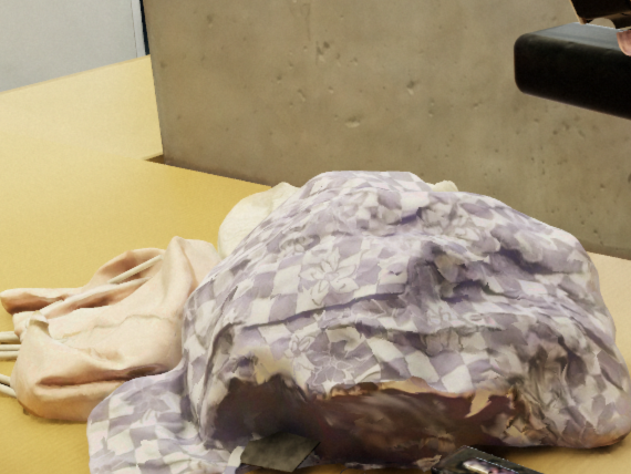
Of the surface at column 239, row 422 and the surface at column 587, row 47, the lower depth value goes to the surface at column 587, row 47.
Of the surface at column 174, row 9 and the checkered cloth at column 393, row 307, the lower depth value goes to the checkered cloth at column 393, row 307.
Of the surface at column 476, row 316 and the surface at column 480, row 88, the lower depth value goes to the surface at column 476, row 316.
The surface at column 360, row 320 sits 0.598 m from the camera.
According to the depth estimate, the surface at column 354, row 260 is 0.617 m from the camera.
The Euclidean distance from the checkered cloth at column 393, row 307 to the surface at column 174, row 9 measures 0.637 m.
